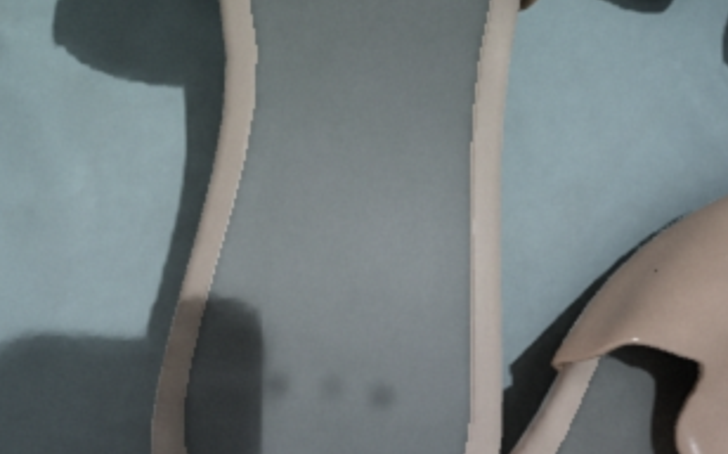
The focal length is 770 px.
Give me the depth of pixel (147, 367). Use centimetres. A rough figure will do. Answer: 18 cm
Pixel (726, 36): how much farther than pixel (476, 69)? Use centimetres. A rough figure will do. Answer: 8 cm
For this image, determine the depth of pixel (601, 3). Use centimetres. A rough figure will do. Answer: 21 cm
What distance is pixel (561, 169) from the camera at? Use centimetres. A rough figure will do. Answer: 20 cm
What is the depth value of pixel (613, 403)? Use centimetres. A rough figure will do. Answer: 18 cm
